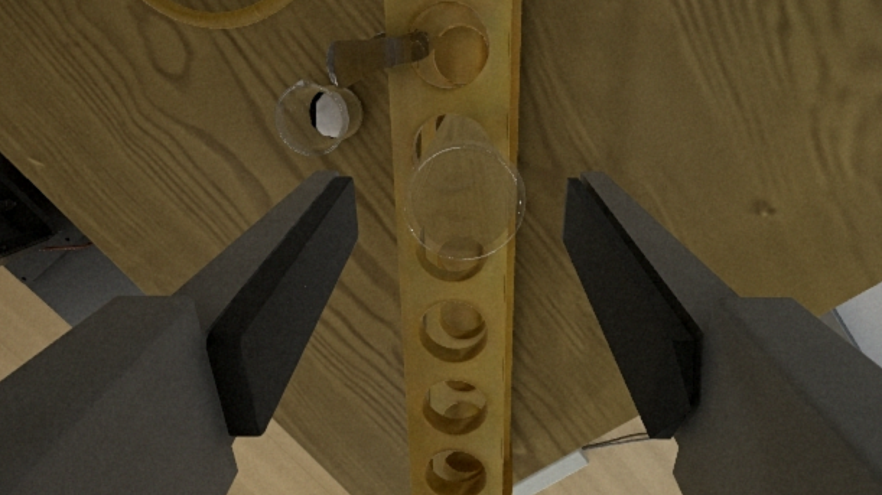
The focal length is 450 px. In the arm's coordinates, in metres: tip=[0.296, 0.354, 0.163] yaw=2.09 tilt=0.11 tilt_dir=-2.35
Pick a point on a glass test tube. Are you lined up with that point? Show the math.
Glass test tube: pixel (471, 173)
Spot straight below the gripper: (472, 115)
Offset right in the picture ≈ 0.002 m
Offset up in the picture ≈ -0.008 m
Picture right, in the arm's axes = (cos(yaw), sin(yaw)) = (cos(2.09), sin(2.09)) = (-0.496, 0.868)
Picture up, in the arm's axes = (-sin(yaw), cos(yaw)) = (-0.868, -0.496)
Move = offset right × picture right + offset up × picture up = 0.002 × (-0.496, 0.868) + (-0.008) × (-0.868, -0.496) = (0.006, 0.006) m
Target = tip + move = (0.296, 0.354) + (0.006, 0.006) = (0.302, 0.360) m
Distance to move = √(0.006² + 0.006²) = 0.008 m
Lined up (within 0.02 m)? 0.008 < 0.02, so yes
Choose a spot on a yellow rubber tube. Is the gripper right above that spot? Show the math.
Yellow rubber tube: pixel (207, 20)
Spot straight below the gripper: (472, 115)
Offset right in the picture ≈ -0.157 m
Offset up in the picture ≈ 0.053 m
Picture right, in the arm's axes = (cos(yaw), sin(yaw)) = (cos(2.09), sin(2.09)) = (-0.496, 0.868)
Picture up, in the arm's axes = (-sin(yaw), cos(yaw)) = (-0.868, -0.496)
Move = offset right × picture right + offset up × picture up = -0.157 × (-0.496, 0.868) + 0.053 × (-0.868, -0.496) = (0.032, -0.163) m
Target = tip + move = (0.296, 0.354) + (0.032, -0.163) = (0.328, 0.191) m
Distance to move = √(0.032² + (-0.163)²) = 0.166 m
Lined up (within 0.02 m)? 0.166 ≥ 0.02, so no
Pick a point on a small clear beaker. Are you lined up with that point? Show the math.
Small clear beaker: pixel (311, 140)
Spot straight below the gripper: (472, 115)
Offset right in the picture ≈ -0.094 m
Offset up in the picture ≈ -0.015 m
Picture right, in the arm's axes = (cos(yaw), sin(yaw)) = (cos(2.09), sin(2.09)) = (-0.496, 0.868)
Picture up, in the arm's axes = (-sin(yaw), cos(yaw)) = (-0.868, -0.496)
Move = offset right × picture right + offset up × picture up = -0.094 × (-0.496, 0.868) + (-0.015) × (-0.868, -0.496) = (0.060, -0.074) m
Target = tip + move = (0.296, 0.354) + (0.060, -0.074) = (0.356, 0.280) m
Distance to move = √(0.060² + (-0.074)²) = 0.095 m
Lined up (within 0.02 m)? 0.095 ≥ 0.02, so no
